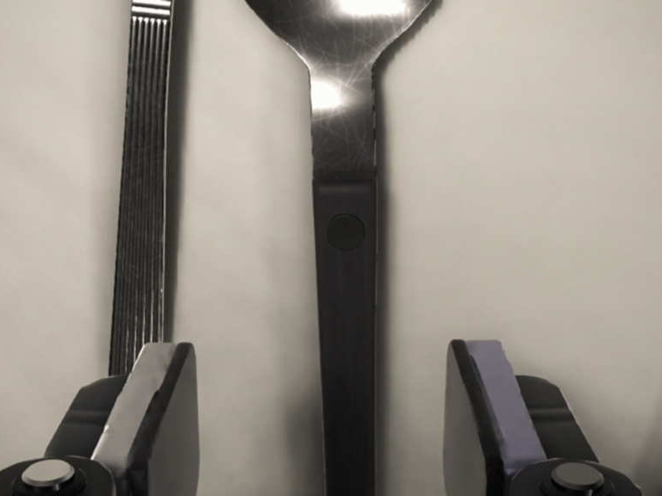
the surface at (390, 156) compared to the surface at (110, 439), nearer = The surface at (110, 439).
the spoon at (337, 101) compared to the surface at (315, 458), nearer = The spoon at (337, 101).
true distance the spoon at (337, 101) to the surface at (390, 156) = 18 mm.
